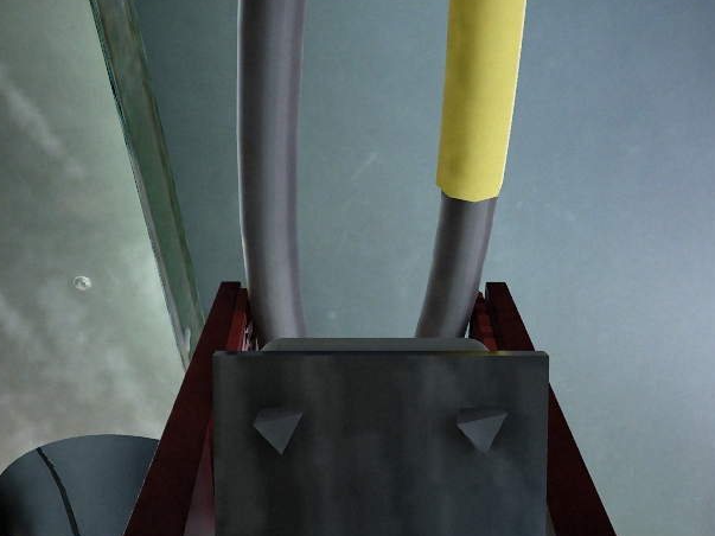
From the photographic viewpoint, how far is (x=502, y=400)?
68mm

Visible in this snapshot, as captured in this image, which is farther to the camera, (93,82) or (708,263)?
(708,263)

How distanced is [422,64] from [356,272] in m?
0.12

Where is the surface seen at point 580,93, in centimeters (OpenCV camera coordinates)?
(10.5, -8.2, 39.9)

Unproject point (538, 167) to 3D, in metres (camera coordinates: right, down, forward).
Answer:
(0.091, -0.050, 0.424)

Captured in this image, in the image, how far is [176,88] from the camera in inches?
15.65

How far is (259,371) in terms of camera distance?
6.8 cm

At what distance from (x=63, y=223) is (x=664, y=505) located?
1.447ft

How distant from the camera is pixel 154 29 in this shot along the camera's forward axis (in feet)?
1.25

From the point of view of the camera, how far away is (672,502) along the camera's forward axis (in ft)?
1.92

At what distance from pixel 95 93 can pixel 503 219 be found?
0.21m

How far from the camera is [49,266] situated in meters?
0.42

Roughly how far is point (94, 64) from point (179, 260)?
127mm

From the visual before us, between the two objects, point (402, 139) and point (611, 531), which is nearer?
point (611, 531)

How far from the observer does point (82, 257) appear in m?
0.41

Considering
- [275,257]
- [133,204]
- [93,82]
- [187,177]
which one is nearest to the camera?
[275,257]

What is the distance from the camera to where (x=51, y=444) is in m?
0.33

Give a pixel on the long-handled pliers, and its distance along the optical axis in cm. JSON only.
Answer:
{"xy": [453, 289], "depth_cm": 15.3}
